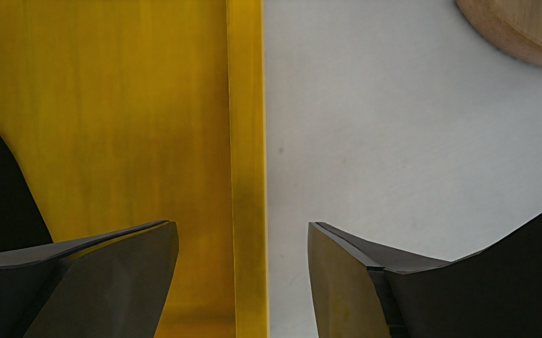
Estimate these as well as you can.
(1) How much space is there between your fingertips and the spot at pixel (520, 192)? In mm, please.
Solution: approximately 176 mm
(2) Lateral shift needed to align the end effector with the spot at pixel (64, 128)? In mm, please.
Solution: left: 104 mm
(3) What left-right shift would put the TCP in line with the spot at pixel (422, 176)? In mm, please.
Solution: right: 97 mm
